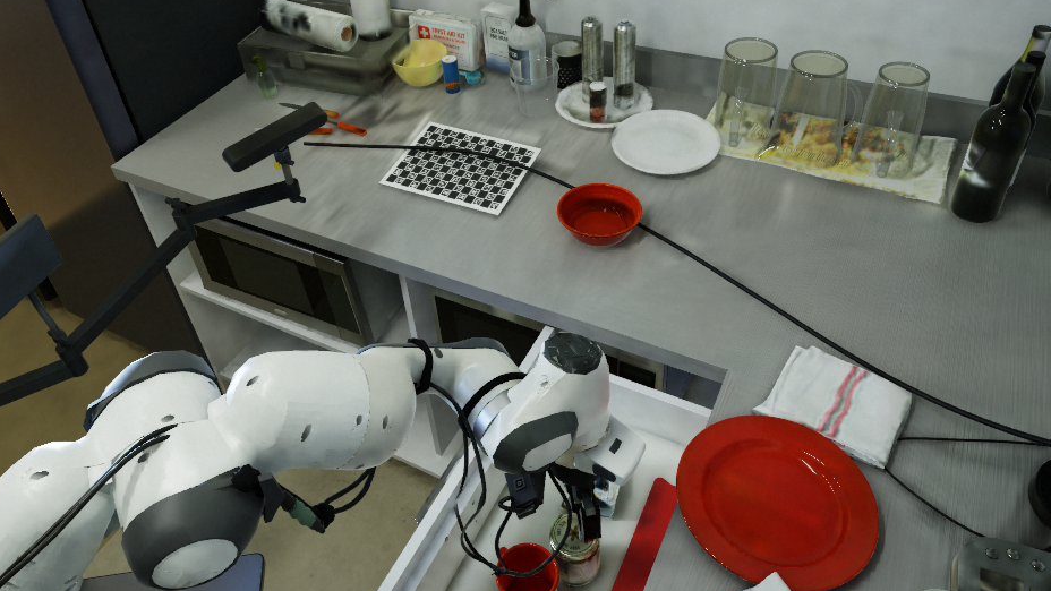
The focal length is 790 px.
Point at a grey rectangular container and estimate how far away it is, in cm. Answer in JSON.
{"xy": [373, 67], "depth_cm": 199.1}
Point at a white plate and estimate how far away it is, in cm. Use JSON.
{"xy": [658, 143], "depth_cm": 176.5}
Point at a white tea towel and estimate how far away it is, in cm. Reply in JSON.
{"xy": [870, 410], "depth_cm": 115.8}
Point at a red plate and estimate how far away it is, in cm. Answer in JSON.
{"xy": [779, 513], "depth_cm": 106.9}
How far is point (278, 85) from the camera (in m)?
2.162
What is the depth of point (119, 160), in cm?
196.7
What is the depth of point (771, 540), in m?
1.042
